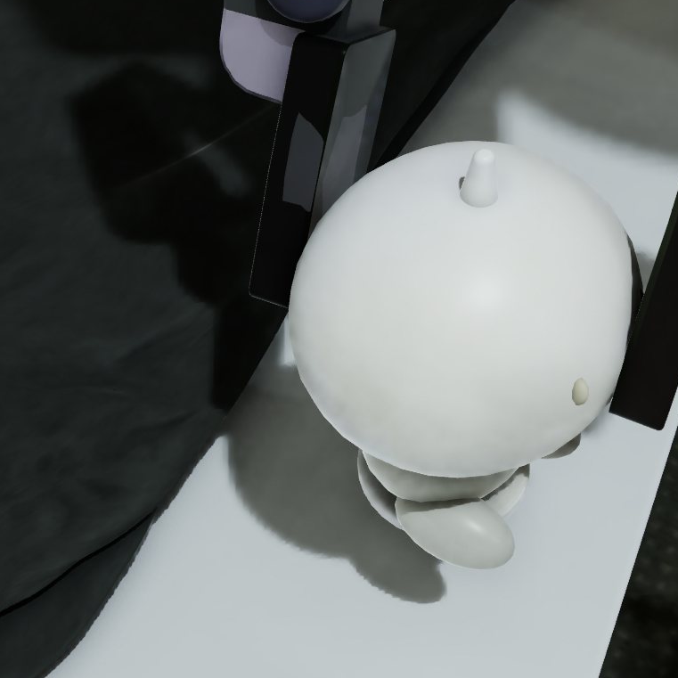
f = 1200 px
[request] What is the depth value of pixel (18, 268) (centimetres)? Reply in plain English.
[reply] It's 24.1 centimeters away.
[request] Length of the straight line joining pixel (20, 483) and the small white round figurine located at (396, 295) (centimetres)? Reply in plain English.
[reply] roughly 8.8 centimeters
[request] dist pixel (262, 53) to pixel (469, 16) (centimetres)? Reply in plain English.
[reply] About 19.0 centimeters, straight-line.
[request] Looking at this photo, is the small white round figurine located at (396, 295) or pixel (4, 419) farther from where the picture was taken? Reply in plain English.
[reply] I think pixel (4, 419).
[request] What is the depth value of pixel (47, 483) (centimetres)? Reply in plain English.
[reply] I'd say 20.4 centimeters.
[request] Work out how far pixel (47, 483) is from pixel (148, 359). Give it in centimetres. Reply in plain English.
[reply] Looks like 3.9 centimeters.
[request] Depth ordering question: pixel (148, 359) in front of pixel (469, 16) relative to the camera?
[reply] yes
